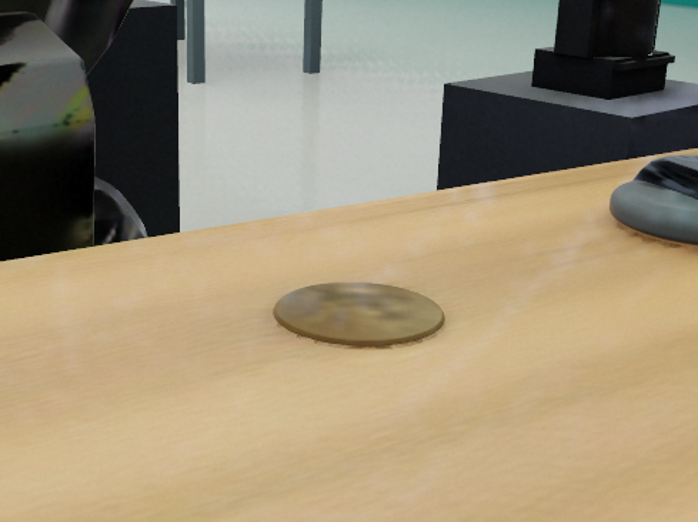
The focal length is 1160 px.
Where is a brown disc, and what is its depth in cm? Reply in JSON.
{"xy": [411, 321], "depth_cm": 33.5}
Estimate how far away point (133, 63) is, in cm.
115.9
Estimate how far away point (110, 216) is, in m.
0.76
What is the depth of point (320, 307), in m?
0.34
